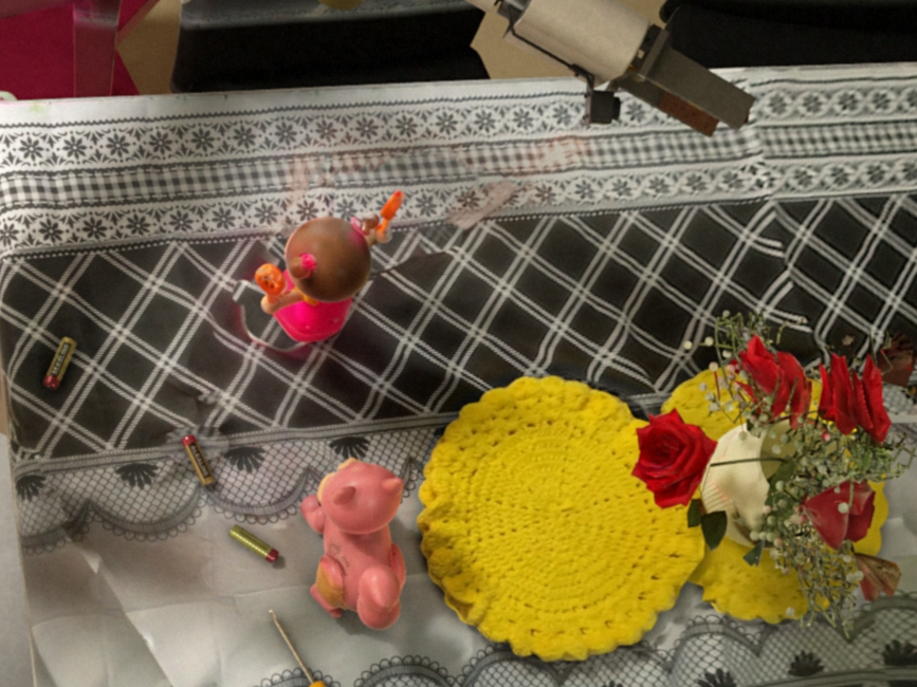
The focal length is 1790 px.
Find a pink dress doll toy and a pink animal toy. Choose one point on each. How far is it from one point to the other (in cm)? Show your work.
Pink dress doll toy: pixel (325, 252), depth ~ 158.9 cm
Pink animal toy: pixel (374, 496), depth ~ 156.6 cm
Gap across the image ~ 22.1 cm
Depth gap = 158.9 - 156.6 = 2.3 cm
Distance = sqrt(gap across the image**2 + depth gap**2) = sqrt(22.1**2 + 2.3**2) = 22.2 cm
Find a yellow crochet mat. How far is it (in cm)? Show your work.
Position in the image: (512, 549)
Opposite edges: (483, 394), (616, 646)
Apparent size = sqrt((616 - 483)**2 + (646 - 394)**2) = 285 px
Real size ~ 27.8 cm
Depth = focal length * real size / apparent size = 1790 * 27.8 / 285 = 174.6 cm
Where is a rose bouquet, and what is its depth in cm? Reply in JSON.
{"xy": [666, 452], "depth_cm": 162.0}
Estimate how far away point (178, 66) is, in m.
2.08
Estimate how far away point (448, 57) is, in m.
2.19
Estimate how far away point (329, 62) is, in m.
2.14
